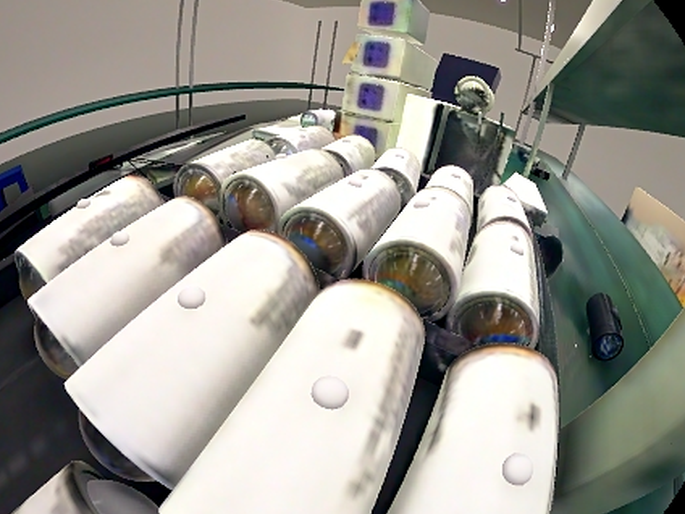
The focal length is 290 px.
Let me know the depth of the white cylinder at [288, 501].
approx. 1.8 inches
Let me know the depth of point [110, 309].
approx. 3.4 inches
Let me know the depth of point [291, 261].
approx. 4.7 inches
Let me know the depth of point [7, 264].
approx. 4.0 inches
